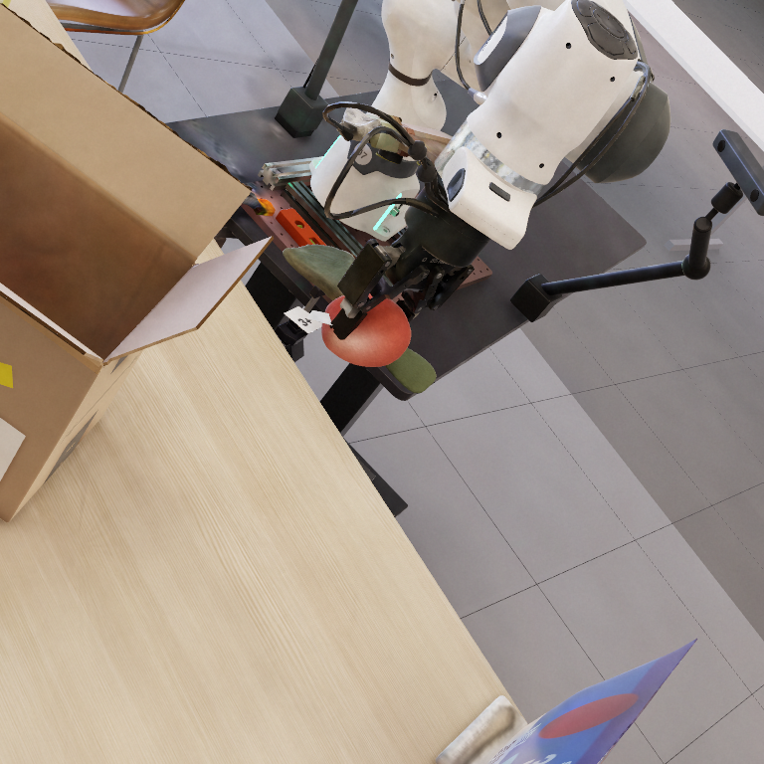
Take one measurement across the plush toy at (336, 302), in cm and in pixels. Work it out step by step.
Real size ≈ 20.0 cm
Edge pixels: (283, 249), (424, 390)
Size in pixels = √((424 - 283)² + (390 - 249)²) = 199 px
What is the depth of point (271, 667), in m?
1.19
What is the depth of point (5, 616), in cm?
105.9
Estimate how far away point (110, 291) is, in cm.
120.2
